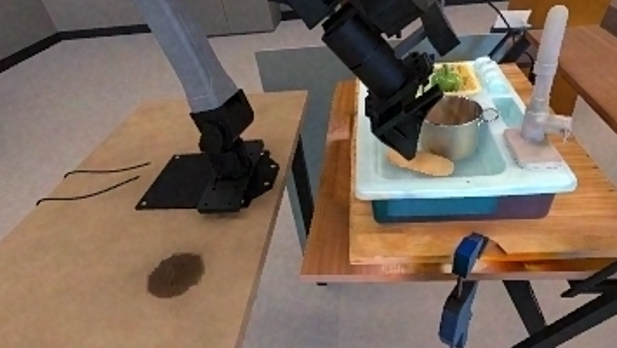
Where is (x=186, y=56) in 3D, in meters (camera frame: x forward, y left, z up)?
(0.556, 0.169, 0.165)

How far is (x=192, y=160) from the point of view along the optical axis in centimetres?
77.4

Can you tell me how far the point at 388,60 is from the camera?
1.501 ft

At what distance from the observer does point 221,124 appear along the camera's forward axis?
598mm

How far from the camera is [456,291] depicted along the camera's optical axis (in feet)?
1.575

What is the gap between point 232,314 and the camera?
1.594 feet

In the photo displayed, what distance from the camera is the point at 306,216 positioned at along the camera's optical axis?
1.170m

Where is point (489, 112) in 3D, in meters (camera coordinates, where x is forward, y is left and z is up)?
(0.568, -0.278, 0.095)

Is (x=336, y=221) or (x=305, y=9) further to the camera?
(x=336, y=221)

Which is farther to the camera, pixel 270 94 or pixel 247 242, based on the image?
pixel 270 94

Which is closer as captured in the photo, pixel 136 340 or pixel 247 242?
pixel 136 340

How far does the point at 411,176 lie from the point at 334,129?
25.4 cm

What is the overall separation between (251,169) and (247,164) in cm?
1.6

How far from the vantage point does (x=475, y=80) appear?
0.640 m

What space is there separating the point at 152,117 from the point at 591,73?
936 millimetres

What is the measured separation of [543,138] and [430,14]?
218 millimetres

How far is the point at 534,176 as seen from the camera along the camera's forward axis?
439 mm
